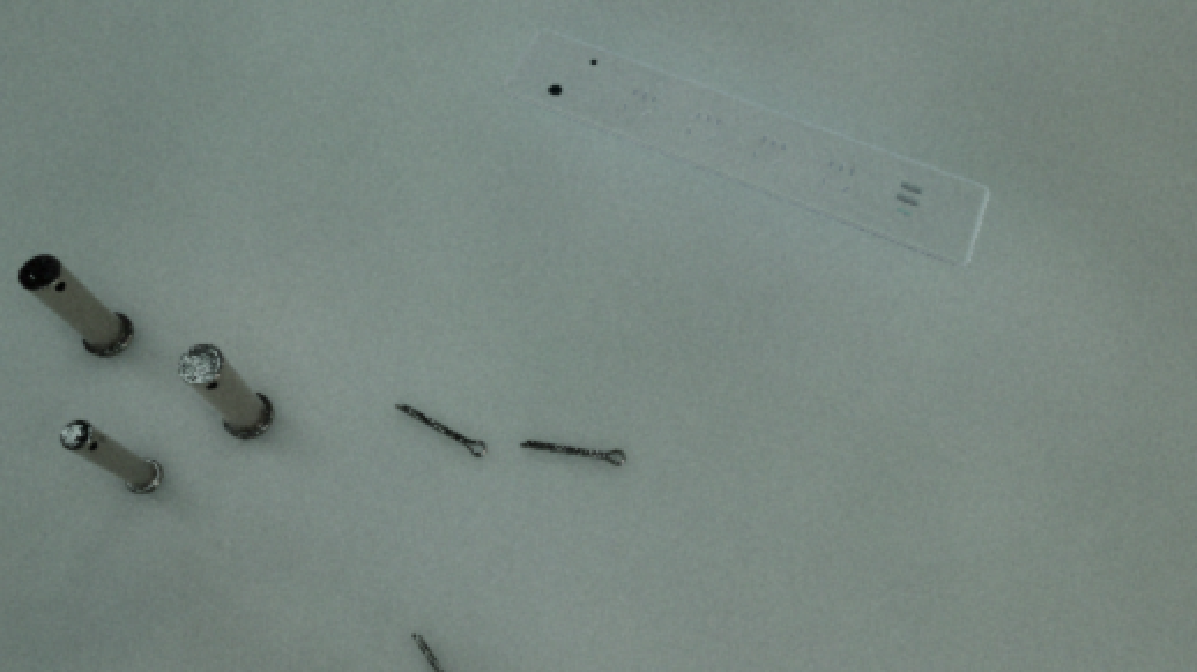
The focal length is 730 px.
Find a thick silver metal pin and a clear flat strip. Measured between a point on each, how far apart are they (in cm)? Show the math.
Thick silver metal pin: pixel (45, 280), depth ≈ 33.6 cm
Clear flat strip: pixel (717, 144), depth ≈ 44.0 cm
Offset across the image ≈ 35.2 cm
Depth offset = 44.0 − 33.6 = 10.4 cm
Distance = √(offset across the image² + depth offset²) = √(35.2² + 10.4²) = 36.7 cm
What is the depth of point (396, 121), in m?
0.453
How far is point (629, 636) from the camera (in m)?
0.336
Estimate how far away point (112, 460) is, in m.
0.326
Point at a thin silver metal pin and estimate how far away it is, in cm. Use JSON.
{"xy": [107, 451], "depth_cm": 32.0}
